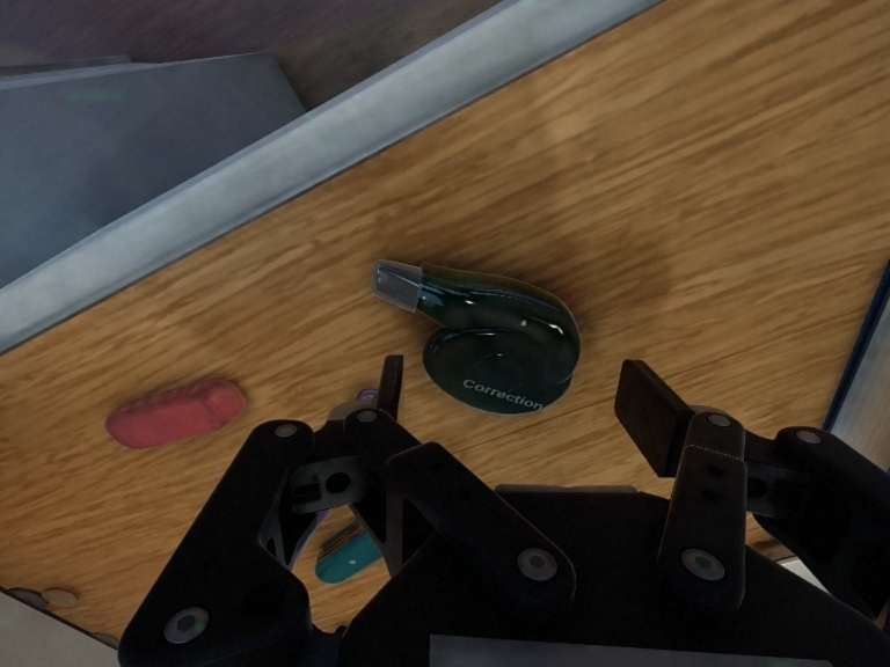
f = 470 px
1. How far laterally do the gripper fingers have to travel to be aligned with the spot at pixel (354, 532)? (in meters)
0.070 m left.
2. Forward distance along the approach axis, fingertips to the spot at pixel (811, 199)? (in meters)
Approx. 0.011 m.
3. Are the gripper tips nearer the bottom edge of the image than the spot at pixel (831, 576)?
No.
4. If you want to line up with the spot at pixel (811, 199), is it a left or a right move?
Right.
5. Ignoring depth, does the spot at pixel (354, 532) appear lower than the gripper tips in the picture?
Yes.
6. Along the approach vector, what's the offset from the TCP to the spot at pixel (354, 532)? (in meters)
Approx. 0.038 m.
